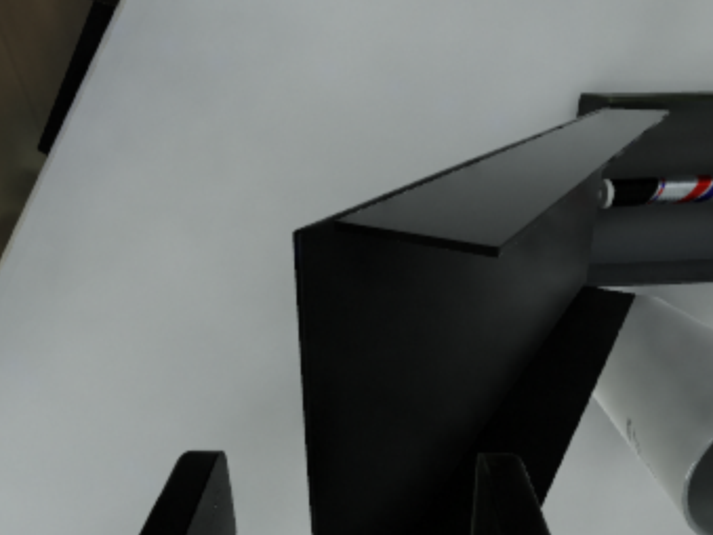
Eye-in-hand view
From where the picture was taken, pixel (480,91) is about 30.2 cm away.
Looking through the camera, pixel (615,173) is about 32.0 cm away.
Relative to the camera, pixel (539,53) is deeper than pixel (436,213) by 20.9 cm.
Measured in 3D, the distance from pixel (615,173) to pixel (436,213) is 26.8 cm.
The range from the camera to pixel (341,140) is 30.4 cm.
